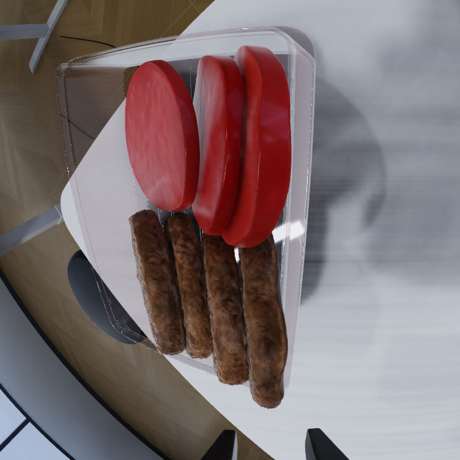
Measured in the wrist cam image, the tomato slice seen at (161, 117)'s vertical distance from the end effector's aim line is 10 cm up.
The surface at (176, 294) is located 9 cm from the end effector's fingertips.
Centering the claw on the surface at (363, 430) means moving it 9 cm right and 17 cm down.
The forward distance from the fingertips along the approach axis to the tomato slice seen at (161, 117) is 8 cm.
